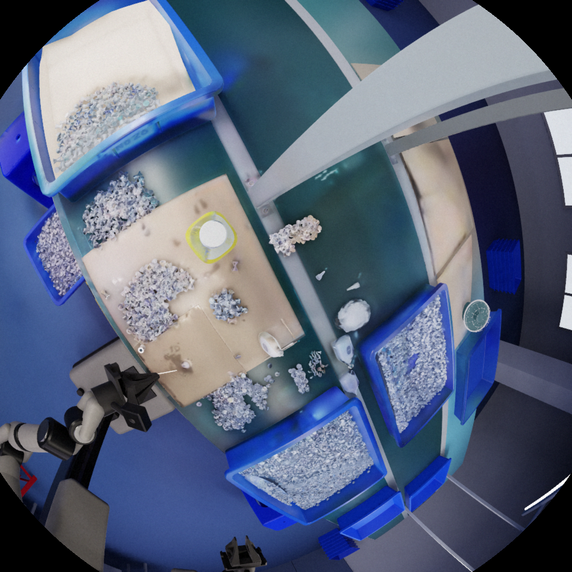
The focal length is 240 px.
**Is it more than 28 cm from the camera to the blue crate near x=393, y=322? Reply YES or NO.**
YES

**Camera distance of the point at x=272, y=236?**
roughly 48.5 cm

**Looking at this photo, what's the depth of the point at x=453, y=153?**
roughly 69.8 cm

**What depth would a depth sensor at the camera report for the point at x=408, y=380?**
roughly 74.1 cm

